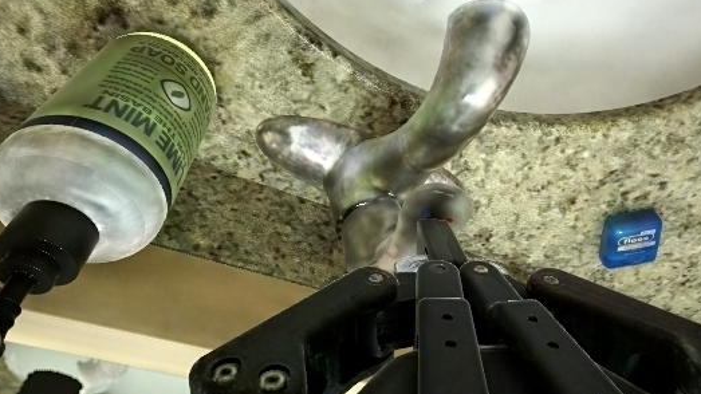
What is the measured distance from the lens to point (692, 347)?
94 mm

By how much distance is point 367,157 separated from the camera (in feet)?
0.872

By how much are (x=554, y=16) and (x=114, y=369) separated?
1.333 feet

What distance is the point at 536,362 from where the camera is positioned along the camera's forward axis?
86 millimetres

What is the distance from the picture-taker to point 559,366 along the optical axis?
8.3 cm

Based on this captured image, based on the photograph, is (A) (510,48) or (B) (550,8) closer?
(A) (510,48)

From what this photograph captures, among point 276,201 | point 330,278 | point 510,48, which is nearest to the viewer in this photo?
point 510,48

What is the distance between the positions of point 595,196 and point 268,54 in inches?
10.14

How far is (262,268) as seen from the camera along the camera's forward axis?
0.278 metres

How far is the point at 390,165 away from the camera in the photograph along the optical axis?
0.815 ft

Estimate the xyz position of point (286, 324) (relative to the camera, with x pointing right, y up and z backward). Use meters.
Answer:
(-0.014, -0.029, -0.102)

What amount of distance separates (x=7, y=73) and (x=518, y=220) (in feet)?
1.179

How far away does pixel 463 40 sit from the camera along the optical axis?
19.6 cm

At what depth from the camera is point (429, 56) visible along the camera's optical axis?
400 millimetres

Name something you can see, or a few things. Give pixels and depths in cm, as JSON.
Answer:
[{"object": "blue floss box", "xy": [633, 245], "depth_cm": 34.5}, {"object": "tap", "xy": [346, 168], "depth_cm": 28.4}, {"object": "green soap bottle", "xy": [111, 121], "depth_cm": 18.9}]

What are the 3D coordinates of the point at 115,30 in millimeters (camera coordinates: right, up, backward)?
(-133, 94, -263)

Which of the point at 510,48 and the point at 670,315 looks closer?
the point at 670,315

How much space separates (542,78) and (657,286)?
8.66 inches
